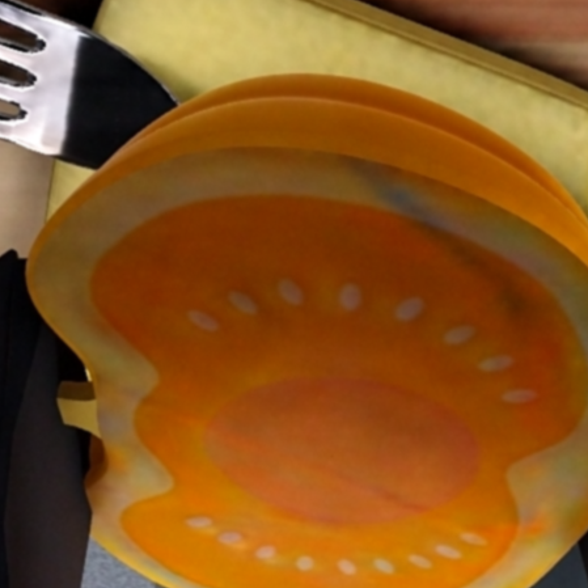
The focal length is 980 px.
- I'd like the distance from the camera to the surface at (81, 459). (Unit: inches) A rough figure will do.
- 4in
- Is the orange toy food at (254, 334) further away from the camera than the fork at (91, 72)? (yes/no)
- no
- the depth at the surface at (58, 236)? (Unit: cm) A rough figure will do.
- 7cm
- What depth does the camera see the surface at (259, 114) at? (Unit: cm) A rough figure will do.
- 6cm
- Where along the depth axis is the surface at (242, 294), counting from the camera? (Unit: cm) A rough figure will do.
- 7cm
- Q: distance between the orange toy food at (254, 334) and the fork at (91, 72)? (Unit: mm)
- 95mm
